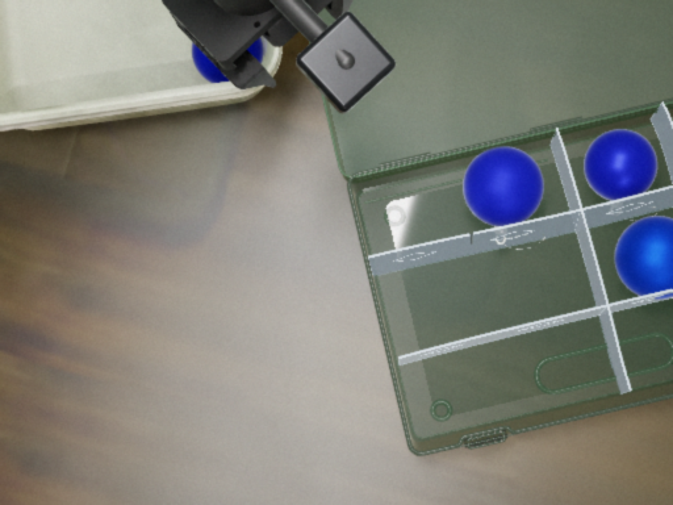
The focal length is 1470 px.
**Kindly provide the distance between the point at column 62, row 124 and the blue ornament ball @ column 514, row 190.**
Approx. 323 millimetres.

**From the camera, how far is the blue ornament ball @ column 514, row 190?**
Approx. 984 millimetres.

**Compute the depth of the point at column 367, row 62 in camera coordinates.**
Approx. 822 millimetres.

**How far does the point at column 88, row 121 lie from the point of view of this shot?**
Approx. 1049 millimetres.

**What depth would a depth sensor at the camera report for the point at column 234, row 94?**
Approx. 994 millimetres.

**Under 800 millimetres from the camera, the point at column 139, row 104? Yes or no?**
No.

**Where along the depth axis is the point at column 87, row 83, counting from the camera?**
Approx. 1065 millimetres.

